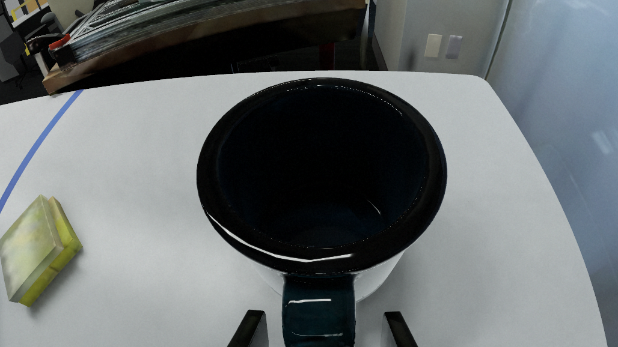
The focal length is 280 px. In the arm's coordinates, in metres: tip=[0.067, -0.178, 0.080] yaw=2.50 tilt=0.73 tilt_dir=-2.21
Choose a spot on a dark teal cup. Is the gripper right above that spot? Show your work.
Dark teal cup: at (333, 217)
Where the gripper would land: (325, 333)
Offset right in the image ≈ 0.005 m
Offset up in the image ≈ 0.075 m
Image right, in the arm's axes = (cos(yaw), sin(yaw)) = (cos(2.50), sin(2.50)) = (-0.801, 0.598)
Image up, in the arm's axes = (-sin(yaw), cos(yaw)) = (-0.598, -0.801)
Move = offset right * image right + offset up * image up = 0.005 * (-0.801, 0.598) + 0.075 * (-0.598, -0.801) = (-0.049, -0.057) m
Target = tip + move = (0.067, -0.178) + (-0.049, -0.057) = (0.018, -0.235) m
Distance to move = sqrt((-0.049)^2 + (-0.057)^2) = 0.075 m
Lined up (within 0.02 m)? 0.075 >= 0.02, so no
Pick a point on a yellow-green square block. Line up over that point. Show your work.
Yellow-green square block: at (52, 269)
Where the gripper would land: (325, 333)
Offset right in the image ≈ -0.223 m
Offset up in the image ≈ -0.001 m
Image right, in the arm's axes = (cos(yaw), sin(yaw)) = (cos(2.50), sin(2.50)) = (-0.801, 0.598)
Image up, in the arm's axes = (-sin(yaw), cos(yaw)) = (-0.598, -0.801)
Move = offset right * image right + offset up * image up = -0.223 * (-0.801, 0.598) + (-0.001) * (-0.598, -0.801) = (0.179, -0.133) m
Target = tip + move = (0.067, -0.178) + (0.179, -0.133) = (0.246, -0.311) m
Distance to move = sqrt(0.179^2 + (-0.133)^2) = 0.223 m
Lined up before moving (within 0.02 m)? 0.223 >= 0.02, so no
